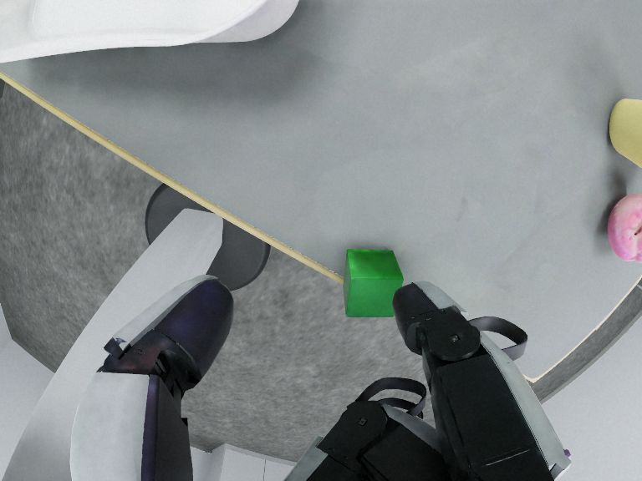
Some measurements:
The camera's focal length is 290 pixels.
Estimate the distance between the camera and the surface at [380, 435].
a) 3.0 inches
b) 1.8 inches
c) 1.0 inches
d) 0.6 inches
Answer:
a
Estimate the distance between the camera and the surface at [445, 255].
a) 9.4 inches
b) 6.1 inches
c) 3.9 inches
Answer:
a
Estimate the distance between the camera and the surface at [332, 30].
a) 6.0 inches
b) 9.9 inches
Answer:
a
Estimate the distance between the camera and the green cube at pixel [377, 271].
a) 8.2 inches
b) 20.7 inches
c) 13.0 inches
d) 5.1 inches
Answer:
a
